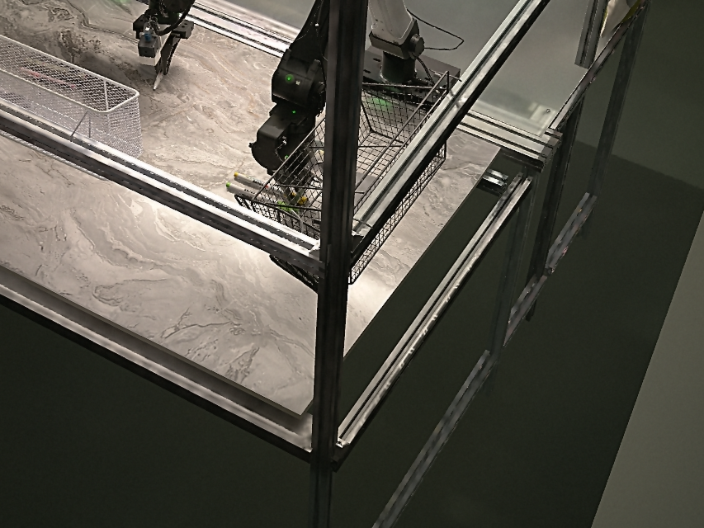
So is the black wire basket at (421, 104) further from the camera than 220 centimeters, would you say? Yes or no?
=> No
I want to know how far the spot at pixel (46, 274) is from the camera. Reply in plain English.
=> Roughly 208 centimeters from the viewpoint.
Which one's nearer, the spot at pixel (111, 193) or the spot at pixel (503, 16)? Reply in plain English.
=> The closer one is the spot at pixel (111, 193).
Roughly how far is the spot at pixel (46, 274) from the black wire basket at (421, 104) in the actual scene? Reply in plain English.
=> Looks like 72 centimeters.
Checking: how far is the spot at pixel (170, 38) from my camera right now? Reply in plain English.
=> Depth: 236 centimeters.
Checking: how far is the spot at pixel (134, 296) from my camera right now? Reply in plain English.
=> 205 centimeters or so.
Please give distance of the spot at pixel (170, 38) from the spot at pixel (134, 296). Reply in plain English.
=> About 56 centimeters apart.
